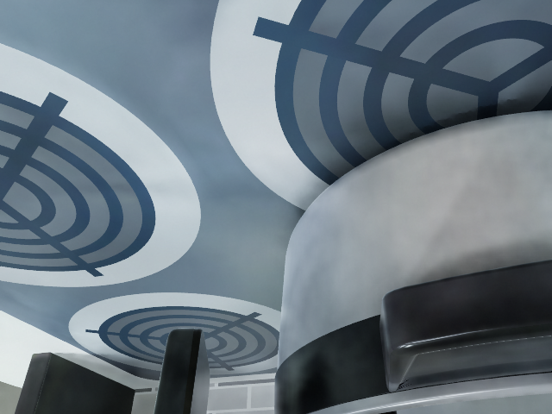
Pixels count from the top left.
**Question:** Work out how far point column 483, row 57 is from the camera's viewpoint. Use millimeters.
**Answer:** 93 millimeters

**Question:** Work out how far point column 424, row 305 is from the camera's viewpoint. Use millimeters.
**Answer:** 62 millimeters

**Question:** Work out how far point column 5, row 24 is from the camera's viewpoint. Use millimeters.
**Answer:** 88 millimeters

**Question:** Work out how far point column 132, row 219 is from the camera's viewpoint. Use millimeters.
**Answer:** 143 millimeters

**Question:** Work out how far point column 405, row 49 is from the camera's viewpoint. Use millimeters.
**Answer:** 92 millimeters

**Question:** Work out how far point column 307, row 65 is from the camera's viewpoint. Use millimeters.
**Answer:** 95 millimeters

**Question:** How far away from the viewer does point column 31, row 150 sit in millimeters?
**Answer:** 117 millimeters

